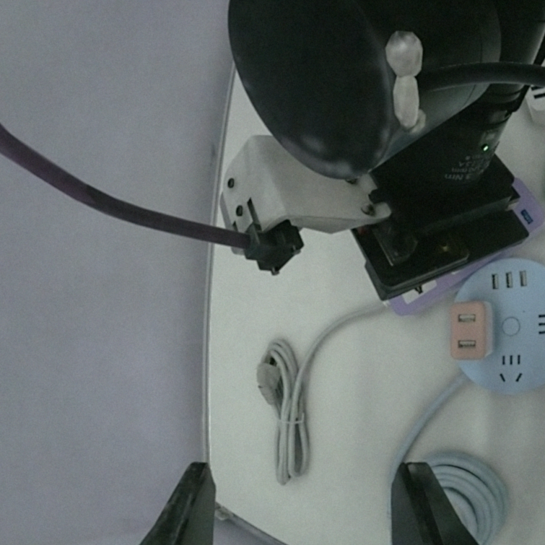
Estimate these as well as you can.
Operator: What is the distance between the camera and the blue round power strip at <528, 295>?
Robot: 8.2 inches
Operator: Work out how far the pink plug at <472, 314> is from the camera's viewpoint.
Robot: 8.2 inches
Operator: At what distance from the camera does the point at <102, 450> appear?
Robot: 17.4 inches
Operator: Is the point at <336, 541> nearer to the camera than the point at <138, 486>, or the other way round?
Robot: The point at <336, 541>
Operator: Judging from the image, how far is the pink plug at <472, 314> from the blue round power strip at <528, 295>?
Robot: 2.2 inches
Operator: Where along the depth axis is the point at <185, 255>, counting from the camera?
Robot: 23.1 inches
